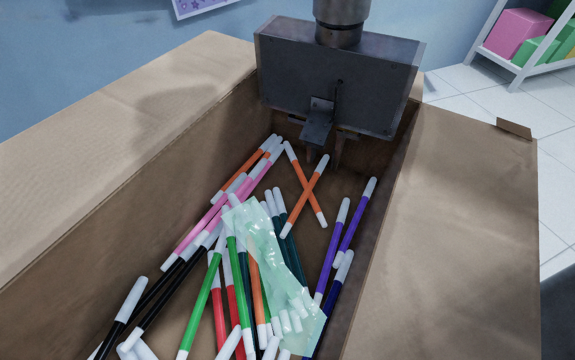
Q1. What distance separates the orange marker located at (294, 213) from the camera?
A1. ~33.9 cm

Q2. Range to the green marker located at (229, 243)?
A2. ~29.7 cm

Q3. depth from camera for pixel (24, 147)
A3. ~21.9 cm

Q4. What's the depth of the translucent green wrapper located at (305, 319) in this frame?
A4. ~26.3 cm

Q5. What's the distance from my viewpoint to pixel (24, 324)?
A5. ~18.2 cm

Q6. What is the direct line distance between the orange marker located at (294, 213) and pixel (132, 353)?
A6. ~19.3 cm

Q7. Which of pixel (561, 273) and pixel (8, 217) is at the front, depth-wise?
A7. Pixel (8, 217)

